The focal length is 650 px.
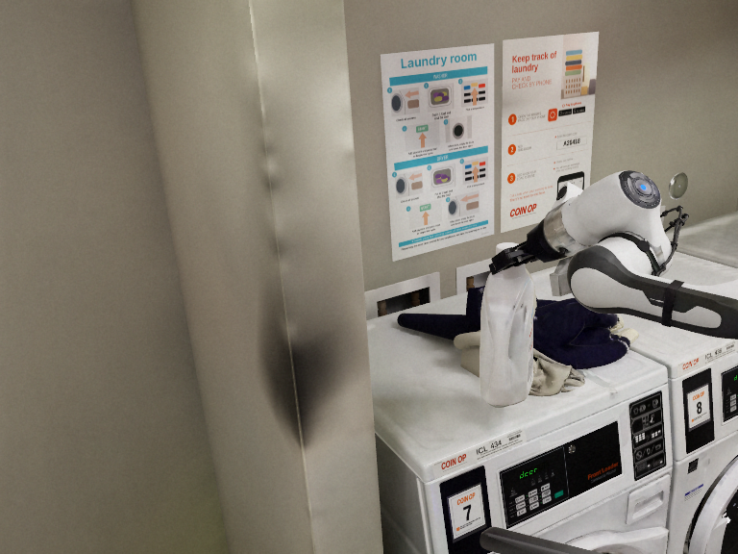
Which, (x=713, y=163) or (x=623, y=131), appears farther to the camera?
(x=713, y=163)

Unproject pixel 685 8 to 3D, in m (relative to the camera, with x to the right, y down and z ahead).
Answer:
(1.156, -0.981, 2.363)

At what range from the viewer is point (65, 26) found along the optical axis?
1.380 m

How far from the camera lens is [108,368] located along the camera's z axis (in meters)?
1.629

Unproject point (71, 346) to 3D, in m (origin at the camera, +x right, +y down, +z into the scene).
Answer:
(-0.721, 0.169, 1.568)

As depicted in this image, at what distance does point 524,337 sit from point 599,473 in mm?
457

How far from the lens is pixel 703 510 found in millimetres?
1684

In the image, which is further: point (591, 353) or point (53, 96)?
point (591, 353)

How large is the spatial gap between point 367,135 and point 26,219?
89.5 cm

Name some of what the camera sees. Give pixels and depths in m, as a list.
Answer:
- white detergent bottle [517, 311]: 1.224 m
- beige cloth [553, 375]: 1.454 m

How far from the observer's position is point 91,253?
60.36 inches

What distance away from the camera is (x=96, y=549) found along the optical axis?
1748mm

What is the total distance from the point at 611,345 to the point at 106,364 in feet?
4.095

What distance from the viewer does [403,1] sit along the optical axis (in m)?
1.771

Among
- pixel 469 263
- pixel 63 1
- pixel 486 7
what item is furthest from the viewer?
pixel 469 263

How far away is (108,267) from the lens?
1.562m

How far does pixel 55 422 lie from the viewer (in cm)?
159.8

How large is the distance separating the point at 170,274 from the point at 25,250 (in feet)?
1.091
